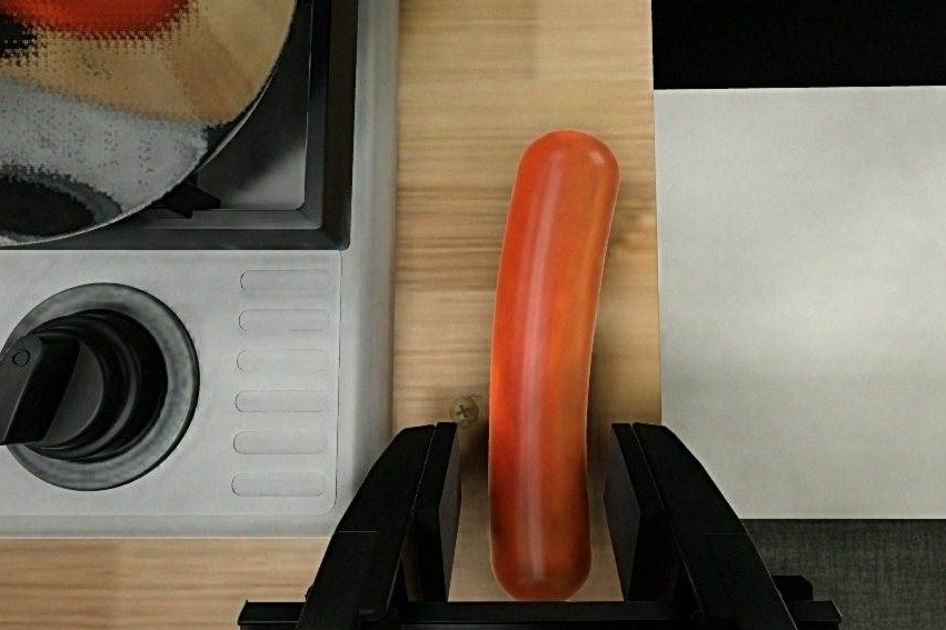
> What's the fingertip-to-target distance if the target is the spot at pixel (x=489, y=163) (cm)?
Distance from the claw tips to the spot at pixel (x=489, y=163) is estimated at 8.4 cm.
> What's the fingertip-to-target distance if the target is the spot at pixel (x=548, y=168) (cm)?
Distance from the claw tips to the spot at pixel (x=548, y=168) is estimated at 7.1 cm.
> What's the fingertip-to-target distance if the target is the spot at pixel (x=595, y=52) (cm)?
Distance from the claw tips to the spot at pixel (x=595, y=52) is estimated at 11.7 cm.
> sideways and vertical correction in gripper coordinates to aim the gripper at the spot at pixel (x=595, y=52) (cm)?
The alignment correction needed for the spot at pixel (x=595, y=52) in the gripper's frame is 1.8 cm to the right and 9.1 cm up.
